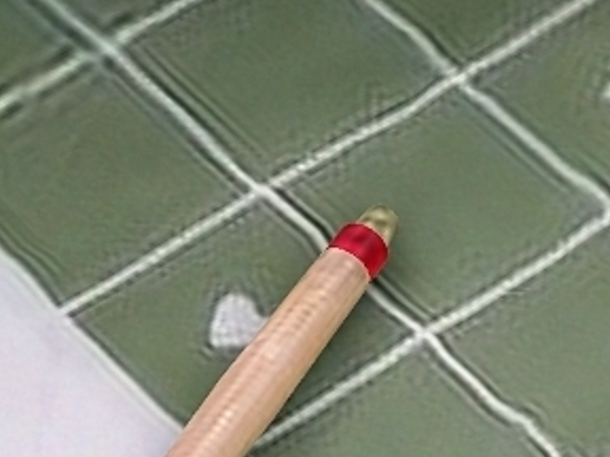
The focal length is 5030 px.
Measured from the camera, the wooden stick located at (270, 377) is 923 mm away.
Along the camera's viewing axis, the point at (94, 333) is 943 mm out.
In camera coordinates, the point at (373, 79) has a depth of 990 mm.
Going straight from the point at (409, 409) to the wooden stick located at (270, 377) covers 29 mm.
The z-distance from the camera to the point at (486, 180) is 973 mm.
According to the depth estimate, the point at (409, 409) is 934 mm from the camera.
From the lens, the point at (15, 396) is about 933 mm away.
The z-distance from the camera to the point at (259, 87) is 987 mm.
